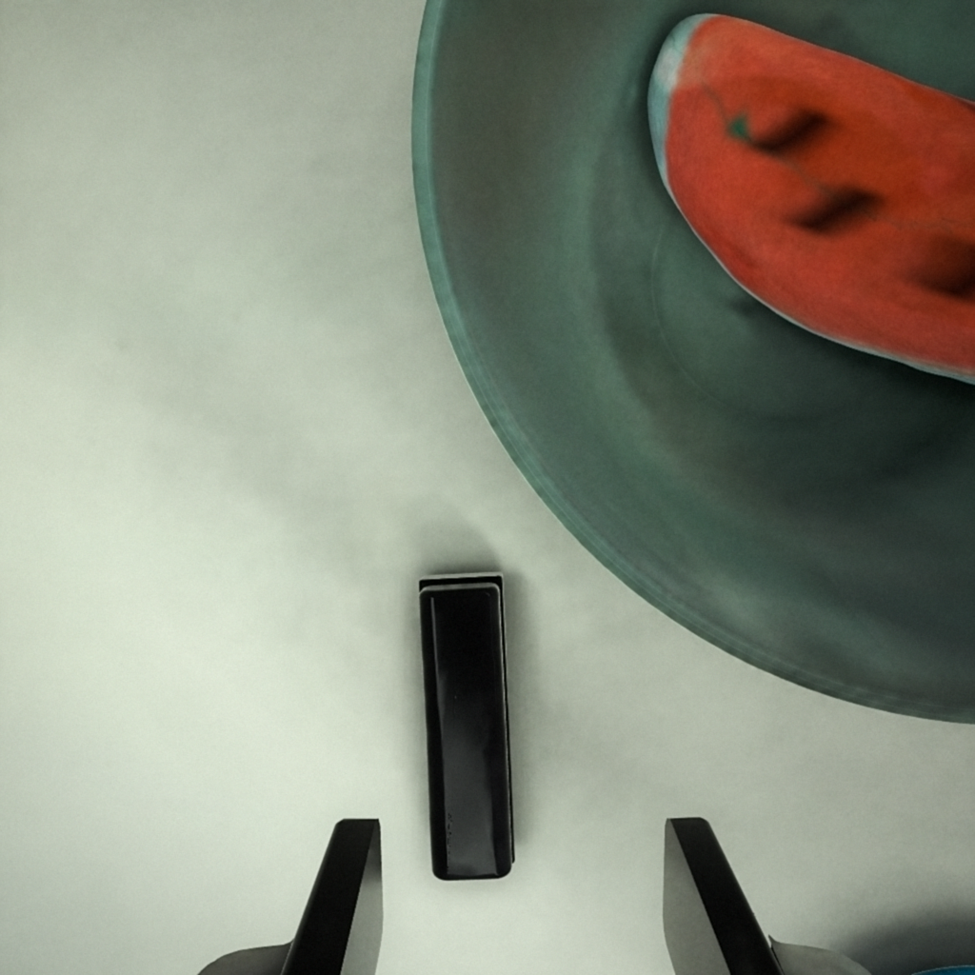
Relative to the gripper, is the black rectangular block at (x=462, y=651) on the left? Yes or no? yes
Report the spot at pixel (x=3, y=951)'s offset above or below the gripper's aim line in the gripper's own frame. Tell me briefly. It's 65 mm down in the gripper's frame.
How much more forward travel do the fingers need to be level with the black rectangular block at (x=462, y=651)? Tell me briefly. 49 mm ahead.
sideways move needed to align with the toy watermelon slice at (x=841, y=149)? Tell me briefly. Close to 60 mm to the right.
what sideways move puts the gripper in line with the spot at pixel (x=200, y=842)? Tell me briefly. Close to 77 mm to the left.
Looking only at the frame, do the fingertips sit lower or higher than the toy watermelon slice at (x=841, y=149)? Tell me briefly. The fingertips are lower in the frame.
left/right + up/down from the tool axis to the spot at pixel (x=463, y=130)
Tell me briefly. Shift it 9 mm to the left and 117 mm up.
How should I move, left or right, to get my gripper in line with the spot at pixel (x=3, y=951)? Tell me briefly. The spot at pixel (x=3, y=951)? left.
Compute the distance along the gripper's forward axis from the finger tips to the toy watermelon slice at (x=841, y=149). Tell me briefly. Still 33 mm.
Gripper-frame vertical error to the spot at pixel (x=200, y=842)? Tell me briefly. Move the gripper 37 mm down.
